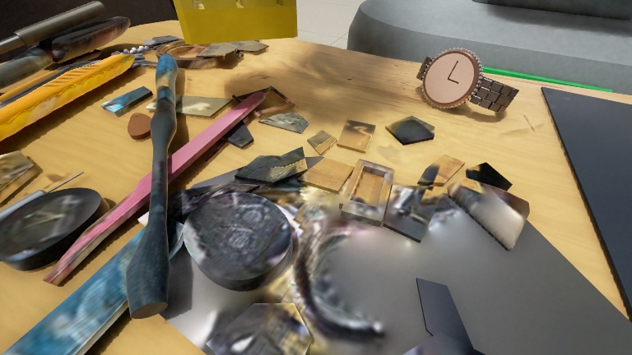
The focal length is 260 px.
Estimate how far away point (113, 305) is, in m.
0.079
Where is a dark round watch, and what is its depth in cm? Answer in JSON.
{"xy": [73, 214], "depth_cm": 10.2}
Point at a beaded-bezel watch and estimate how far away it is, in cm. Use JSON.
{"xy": [440, 89], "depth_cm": 18.1}
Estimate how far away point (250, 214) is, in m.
0.100
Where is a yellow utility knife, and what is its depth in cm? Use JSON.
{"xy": [37, 100], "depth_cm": 15.0}
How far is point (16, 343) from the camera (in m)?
0.071
